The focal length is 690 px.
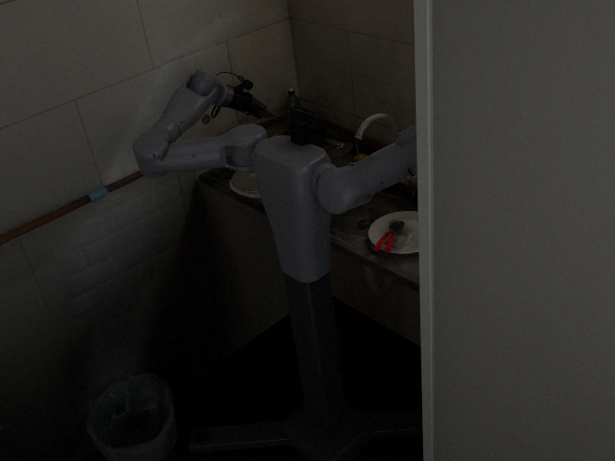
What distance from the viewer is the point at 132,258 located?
257.1cm

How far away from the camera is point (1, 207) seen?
215.5cm

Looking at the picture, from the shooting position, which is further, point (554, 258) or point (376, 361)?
point (376, 361)

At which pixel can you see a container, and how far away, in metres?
[137, 425], 2.643 metres

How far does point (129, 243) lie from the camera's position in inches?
99.90

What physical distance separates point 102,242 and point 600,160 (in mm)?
1803

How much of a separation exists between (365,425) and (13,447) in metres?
1.262

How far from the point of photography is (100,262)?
2480 millimetres

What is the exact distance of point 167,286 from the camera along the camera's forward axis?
2739 millimetres

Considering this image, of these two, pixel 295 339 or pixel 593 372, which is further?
pixel 295 339

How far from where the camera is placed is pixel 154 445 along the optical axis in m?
2.446

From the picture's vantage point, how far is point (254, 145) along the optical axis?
2009 mm

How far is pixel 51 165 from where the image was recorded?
7.277 feet

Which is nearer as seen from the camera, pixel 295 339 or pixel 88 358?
pixel 295 339

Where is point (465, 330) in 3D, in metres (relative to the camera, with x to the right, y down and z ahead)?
(0.359, 0.228, 1.573)

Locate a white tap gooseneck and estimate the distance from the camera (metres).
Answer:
[394, 131], 2.328 metres

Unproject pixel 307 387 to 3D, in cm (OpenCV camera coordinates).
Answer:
(-0.1, 54.8, 242.0)

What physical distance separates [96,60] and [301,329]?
1074mm

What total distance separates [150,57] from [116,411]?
1.354 meters
